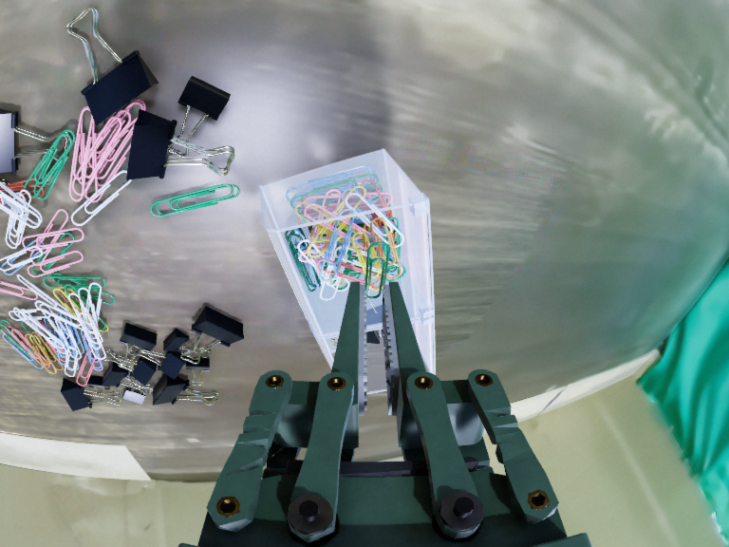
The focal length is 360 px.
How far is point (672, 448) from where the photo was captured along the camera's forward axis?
26.09 inches

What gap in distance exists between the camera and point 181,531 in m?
0.37

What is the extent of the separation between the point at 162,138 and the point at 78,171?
5.1 centimetres

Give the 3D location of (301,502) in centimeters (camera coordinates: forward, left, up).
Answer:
(7.2, 1.5, -5.3)

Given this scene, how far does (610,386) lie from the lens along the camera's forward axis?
803mm

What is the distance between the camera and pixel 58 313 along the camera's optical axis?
0.19m

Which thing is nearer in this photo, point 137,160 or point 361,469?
point 361,469

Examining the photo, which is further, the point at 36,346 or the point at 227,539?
the point at 36,346

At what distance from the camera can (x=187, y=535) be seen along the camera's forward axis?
371 millimetres

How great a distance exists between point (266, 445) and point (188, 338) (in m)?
0.18

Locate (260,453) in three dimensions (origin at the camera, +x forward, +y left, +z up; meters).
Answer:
(0.085, 0.027, -0.047)

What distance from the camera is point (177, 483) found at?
41.7 centimetres

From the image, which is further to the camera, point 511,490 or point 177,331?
point 177,331

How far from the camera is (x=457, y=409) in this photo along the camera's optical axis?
109 mm

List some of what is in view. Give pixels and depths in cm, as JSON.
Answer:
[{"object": "green paper clip", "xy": [383, 276], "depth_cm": 17.4}, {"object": "binder clip", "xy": [97, 93], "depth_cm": 11.7}]

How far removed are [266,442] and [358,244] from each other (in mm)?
124

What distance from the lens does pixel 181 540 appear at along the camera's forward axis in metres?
0.36

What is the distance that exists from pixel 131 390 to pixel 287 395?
24.1 centimetres
